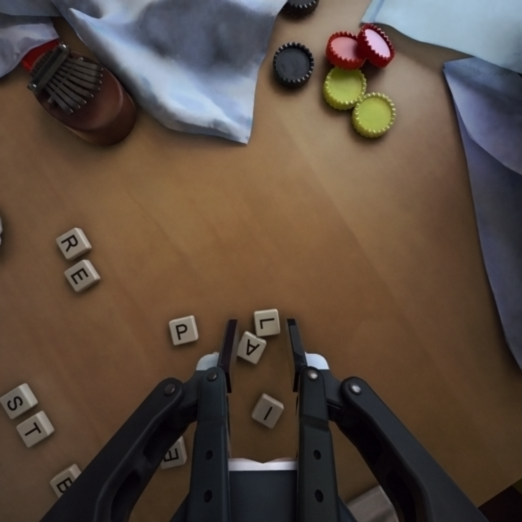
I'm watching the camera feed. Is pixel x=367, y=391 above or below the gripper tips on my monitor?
below

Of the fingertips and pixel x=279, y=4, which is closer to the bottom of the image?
the fingertips

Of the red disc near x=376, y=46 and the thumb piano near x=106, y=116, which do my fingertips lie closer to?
the thumb piano

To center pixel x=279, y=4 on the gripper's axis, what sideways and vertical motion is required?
right: 0.5 inches, then up: 8.3 inches

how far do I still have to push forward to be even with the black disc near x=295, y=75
3.6 inches

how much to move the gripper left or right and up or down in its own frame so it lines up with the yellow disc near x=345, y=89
right: 2.6 inches, then up: 6.4 inches

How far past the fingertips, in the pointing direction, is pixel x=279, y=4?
3.9 inches

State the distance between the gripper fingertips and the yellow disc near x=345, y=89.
7.7 inches

